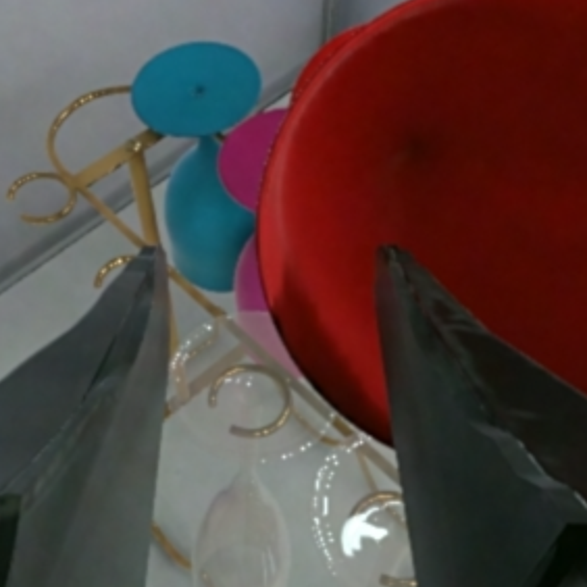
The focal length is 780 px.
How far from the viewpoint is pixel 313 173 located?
19.7cm

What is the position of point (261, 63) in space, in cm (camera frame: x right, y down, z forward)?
(-4.0, -29.3, 95.9)

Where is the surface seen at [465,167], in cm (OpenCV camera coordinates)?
(4.8, -3.6, 22.2)

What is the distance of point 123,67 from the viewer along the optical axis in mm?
772

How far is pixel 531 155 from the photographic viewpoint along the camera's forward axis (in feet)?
0.669

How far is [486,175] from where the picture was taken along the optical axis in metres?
0.217

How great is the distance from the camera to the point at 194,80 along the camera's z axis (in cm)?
43.7

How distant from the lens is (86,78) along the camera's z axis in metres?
0.740

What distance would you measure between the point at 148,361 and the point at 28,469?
57 millimetres

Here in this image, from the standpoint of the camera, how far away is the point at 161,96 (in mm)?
430

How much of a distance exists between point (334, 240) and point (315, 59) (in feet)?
0.339

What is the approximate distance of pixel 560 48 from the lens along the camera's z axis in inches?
6.59
